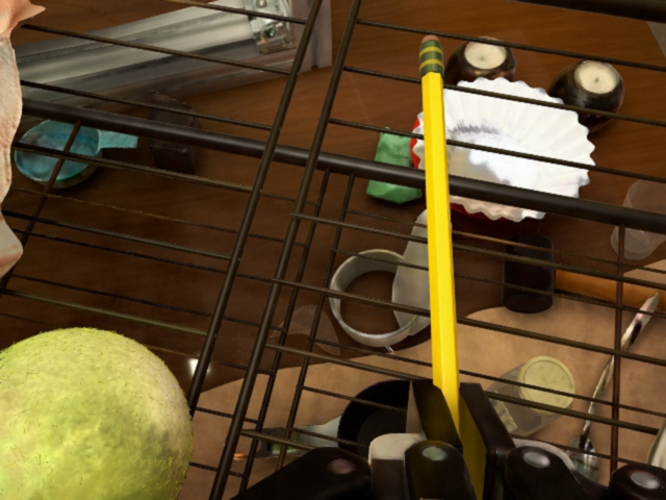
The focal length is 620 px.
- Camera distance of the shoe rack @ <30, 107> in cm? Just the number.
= 46.6
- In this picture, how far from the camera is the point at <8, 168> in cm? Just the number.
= 19.4
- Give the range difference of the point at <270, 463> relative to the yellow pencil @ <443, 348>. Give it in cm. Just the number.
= 32.9
